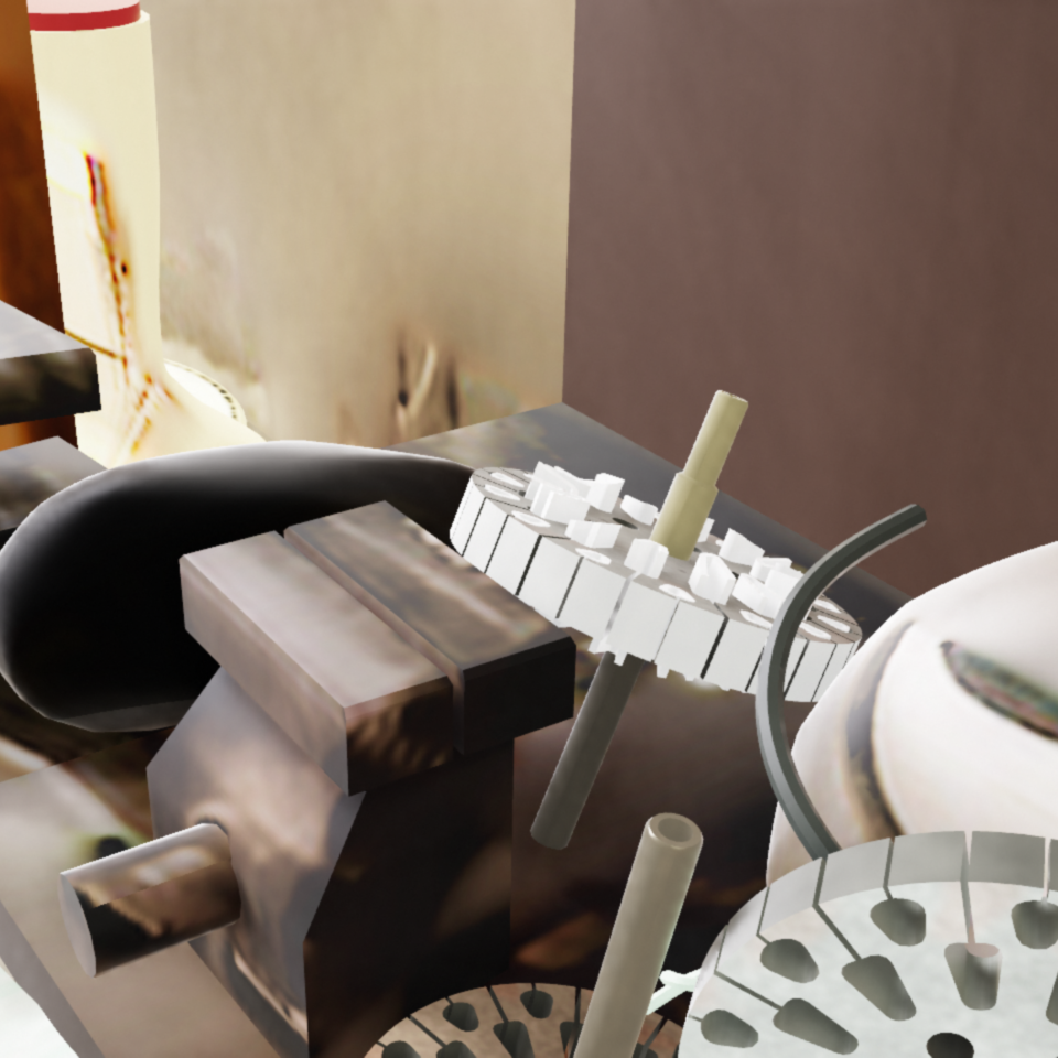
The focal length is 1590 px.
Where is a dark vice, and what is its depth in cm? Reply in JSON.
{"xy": [369, 803], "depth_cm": 39.3}
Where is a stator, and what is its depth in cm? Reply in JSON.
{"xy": [678, 597], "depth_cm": 41.6}
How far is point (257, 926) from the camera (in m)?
0.412
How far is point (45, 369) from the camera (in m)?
0.469
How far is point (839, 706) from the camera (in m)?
0.391
